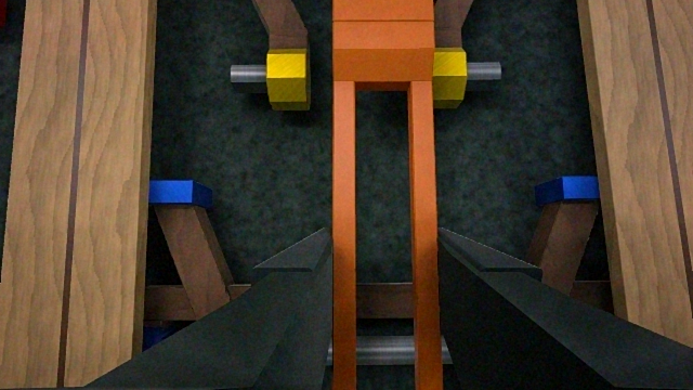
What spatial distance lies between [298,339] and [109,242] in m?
0.062

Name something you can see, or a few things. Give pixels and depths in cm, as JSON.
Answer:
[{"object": "orange toy fork", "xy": [394, 60], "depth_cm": 9.4}, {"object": "brown trestle", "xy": [284, 28], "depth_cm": 11.4}]

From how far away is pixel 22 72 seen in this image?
0.102 m

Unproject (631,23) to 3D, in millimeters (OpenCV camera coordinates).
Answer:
(72, -43, 104)

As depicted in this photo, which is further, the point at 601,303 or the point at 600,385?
the point at 601,303

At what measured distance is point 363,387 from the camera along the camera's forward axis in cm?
11.4

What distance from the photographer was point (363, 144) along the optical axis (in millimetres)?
123

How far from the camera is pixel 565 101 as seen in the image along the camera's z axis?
12.5 centimetres

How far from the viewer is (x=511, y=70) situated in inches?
4.98

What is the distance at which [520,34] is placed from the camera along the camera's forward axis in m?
0.128

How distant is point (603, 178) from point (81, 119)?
0.419 ft

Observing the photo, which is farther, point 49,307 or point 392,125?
point 392,125

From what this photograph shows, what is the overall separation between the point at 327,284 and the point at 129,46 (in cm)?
7.8

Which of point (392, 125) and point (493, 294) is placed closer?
point (493, 294)

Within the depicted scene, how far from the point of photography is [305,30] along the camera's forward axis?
4.47 inches

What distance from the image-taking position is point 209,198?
0.118 metres

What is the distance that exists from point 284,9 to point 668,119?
0.102 m

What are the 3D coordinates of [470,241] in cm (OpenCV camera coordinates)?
(2.6, 0.9, 8.5)
